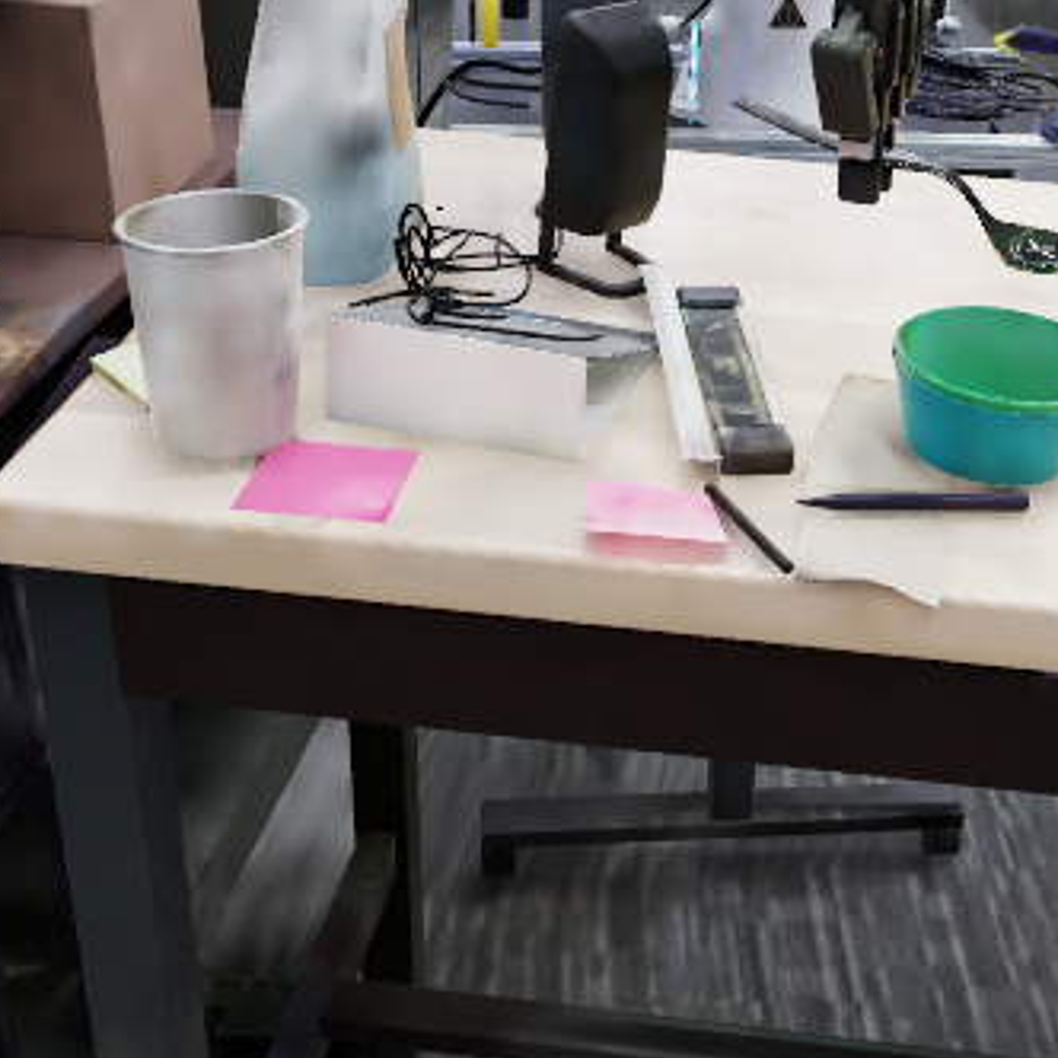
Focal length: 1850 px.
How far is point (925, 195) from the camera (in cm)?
135.0
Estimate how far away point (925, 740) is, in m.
0.930
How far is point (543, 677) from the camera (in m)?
0.934
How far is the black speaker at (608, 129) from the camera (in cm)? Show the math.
True size: about 17.7 cm
Endpoints: (592, 292), (621, 3)
Apparent size = sqrt((621 - 592)^2 + (292 - 3)^2) = 290 px
Depth = focal length * true size / apparent size = 1850 * 17.7 / 290 = 112.9 cm
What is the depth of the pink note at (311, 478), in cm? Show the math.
True size: about 7.7 cm
Endpoints: (254, 473), (404, 487)
Apparent size = sqrt((404 - 254)^2 + (487 - 473)^2) = 151 px
Depth = focal length * true size / apparent size = 1850 * 7.7 / 151 = 94.3 cm
